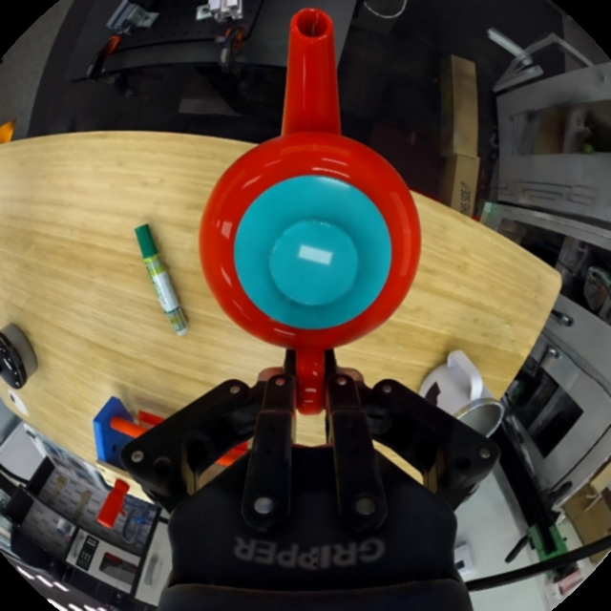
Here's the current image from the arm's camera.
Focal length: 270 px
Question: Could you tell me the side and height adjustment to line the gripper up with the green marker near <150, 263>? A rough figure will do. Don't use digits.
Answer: left seventeen centimetres; up three centimetres

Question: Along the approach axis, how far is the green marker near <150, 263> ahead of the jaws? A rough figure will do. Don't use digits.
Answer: twelve centimetres

